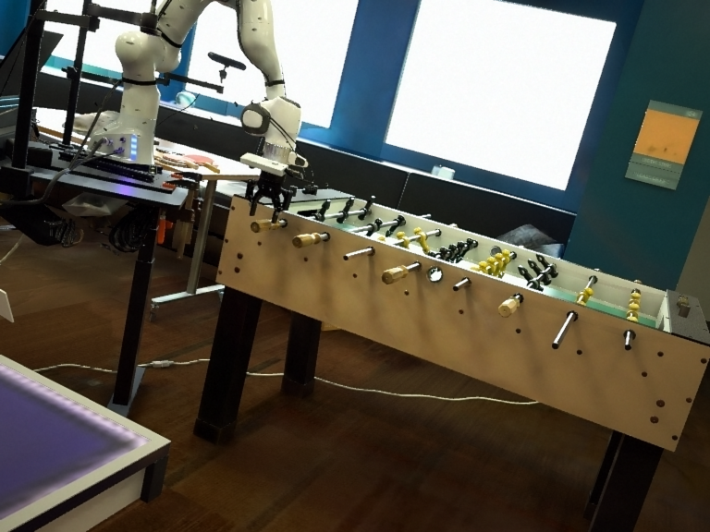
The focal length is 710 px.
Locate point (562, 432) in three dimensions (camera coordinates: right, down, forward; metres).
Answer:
(0.957, 0.769, 3.274)

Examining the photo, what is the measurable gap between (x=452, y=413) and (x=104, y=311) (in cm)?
169.7

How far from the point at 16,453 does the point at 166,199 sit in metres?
1.299

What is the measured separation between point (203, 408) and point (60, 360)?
28.25 inches

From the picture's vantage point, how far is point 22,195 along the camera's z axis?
1916mm

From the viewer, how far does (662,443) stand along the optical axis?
1841mm

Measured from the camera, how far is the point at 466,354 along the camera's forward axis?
2.016 meters

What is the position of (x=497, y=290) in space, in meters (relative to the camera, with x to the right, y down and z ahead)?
(0.394, 0.068, 1.959)

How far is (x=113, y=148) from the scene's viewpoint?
216.4 cm

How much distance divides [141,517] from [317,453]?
73.6cm

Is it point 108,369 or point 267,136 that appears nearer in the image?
point 267,136

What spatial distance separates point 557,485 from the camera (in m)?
2.744

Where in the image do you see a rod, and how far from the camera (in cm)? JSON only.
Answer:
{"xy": [422, 236], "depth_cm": 251.2}

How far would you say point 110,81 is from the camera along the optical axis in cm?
259.4

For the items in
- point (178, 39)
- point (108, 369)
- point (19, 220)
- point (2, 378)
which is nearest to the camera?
point (2, 378)

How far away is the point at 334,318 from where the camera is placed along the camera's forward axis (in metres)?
2.164

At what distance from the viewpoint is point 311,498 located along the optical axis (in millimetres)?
2245

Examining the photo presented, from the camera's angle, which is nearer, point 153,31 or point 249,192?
point 153,31
